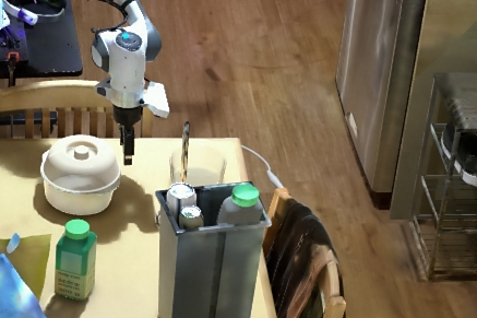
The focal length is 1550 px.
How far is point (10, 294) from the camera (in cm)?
357.0
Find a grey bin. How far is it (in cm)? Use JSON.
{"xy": [193, 306], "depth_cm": 357.7}
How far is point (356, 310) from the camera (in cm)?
495.3
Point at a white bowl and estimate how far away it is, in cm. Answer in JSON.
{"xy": [55, 199], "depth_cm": 402.6}
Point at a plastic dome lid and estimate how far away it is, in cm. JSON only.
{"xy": [71, 164], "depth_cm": 397.0}
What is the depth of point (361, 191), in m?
5.48
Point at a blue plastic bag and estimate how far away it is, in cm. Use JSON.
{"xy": [14, 308], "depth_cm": 356.3}
